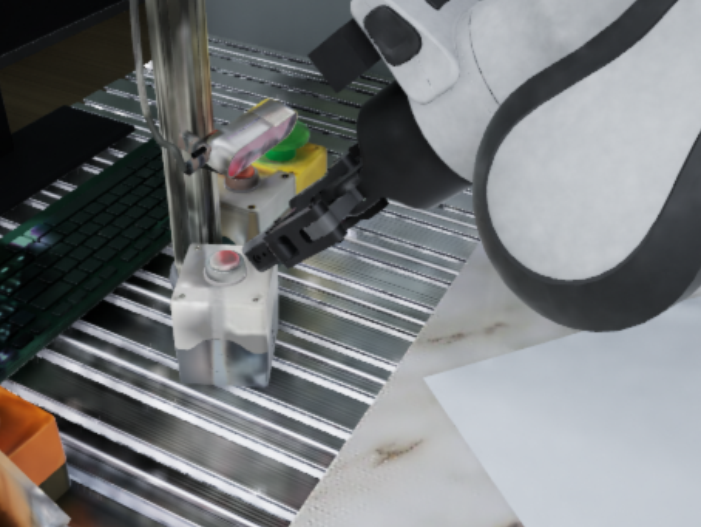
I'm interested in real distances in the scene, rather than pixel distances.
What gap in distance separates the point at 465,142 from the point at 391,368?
0.29 metres

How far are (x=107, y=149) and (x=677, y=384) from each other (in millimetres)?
636

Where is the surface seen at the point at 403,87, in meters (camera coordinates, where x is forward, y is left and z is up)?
(0.434, -0.027, 0.091)

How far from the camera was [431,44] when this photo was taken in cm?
41.7

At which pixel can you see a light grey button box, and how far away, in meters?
[227, 300], 0.603 meters

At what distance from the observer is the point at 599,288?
0.30 metres

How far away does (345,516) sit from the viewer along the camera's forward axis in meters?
0.56

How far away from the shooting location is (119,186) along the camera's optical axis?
834 mm

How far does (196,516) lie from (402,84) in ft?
1.02

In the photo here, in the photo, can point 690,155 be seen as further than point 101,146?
No

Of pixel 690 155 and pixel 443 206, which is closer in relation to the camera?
pixel 690 155

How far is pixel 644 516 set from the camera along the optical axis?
1.839ft

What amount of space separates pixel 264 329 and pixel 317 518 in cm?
13.8

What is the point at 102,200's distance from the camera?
81.3 cm

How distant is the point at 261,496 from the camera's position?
1.862ft

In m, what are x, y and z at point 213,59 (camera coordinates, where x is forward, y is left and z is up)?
(1.141, 0.185, 0.276)

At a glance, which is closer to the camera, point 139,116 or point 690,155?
point 690,155

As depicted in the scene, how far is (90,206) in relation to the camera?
80.3cm
